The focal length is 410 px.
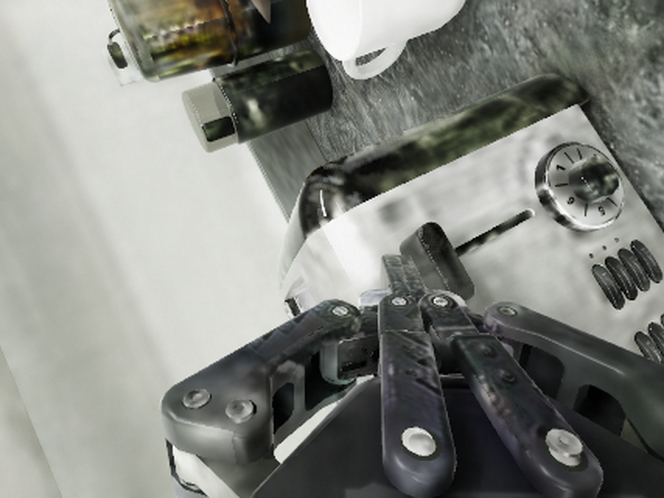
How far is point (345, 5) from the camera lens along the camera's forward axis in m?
0.308

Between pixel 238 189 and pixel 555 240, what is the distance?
49.9 centimetres

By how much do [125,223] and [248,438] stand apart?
58.1 cm

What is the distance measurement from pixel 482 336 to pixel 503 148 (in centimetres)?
14.8

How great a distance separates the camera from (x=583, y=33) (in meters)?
0.227

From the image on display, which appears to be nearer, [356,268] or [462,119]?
[356,268]

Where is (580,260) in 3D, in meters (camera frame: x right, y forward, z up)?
(0.126, 0.208, -0.006)

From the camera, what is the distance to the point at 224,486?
0.248 ft

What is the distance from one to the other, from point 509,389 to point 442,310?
1.50 inches

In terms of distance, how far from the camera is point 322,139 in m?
0.627

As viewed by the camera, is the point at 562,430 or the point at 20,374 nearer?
the point at 562,430

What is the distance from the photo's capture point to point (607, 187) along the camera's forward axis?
20.1 centimetres

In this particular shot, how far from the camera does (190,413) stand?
8.0 centimetres

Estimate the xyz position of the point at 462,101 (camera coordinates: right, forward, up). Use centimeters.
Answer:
(10.6, 33.1, 11.9)

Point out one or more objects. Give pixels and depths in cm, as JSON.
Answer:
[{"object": "black cylindrical container", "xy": [280, 100], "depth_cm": 49.5}]

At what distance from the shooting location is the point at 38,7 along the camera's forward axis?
0.626 m

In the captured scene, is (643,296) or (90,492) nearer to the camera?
(643,296)

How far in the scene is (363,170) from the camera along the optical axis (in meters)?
0.201
